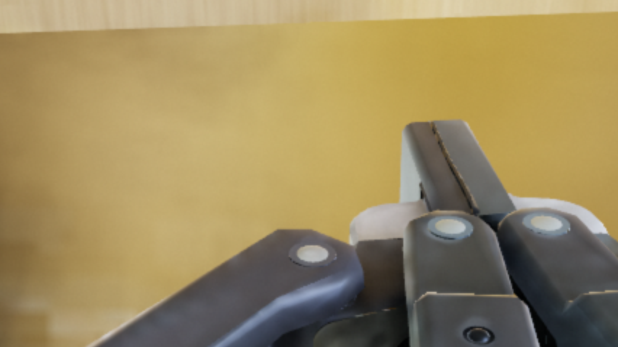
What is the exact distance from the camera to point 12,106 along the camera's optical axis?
0.270 metres

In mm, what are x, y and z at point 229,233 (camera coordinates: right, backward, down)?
(-18, -220, 13)

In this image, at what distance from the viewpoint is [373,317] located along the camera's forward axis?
121 millimetres

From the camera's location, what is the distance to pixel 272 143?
0.254 meters

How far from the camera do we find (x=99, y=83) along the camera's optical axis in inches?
11.11

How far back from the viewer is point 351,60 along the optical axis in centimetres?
29.5

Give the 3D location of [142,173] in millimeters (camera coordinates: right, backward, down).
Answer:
(-42, -241, 0)

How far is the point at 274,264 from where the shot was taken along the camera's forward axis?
0.118 m

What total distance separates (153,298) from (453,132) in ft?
0.249

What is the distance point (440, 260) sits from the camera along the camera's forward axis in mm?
120

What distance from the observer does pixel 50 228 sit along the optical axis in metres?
0.221

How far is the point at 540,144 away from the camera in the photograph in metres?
0.253

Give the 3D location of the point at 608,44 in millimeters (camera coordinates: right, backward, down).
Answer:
(92, -303, -40)
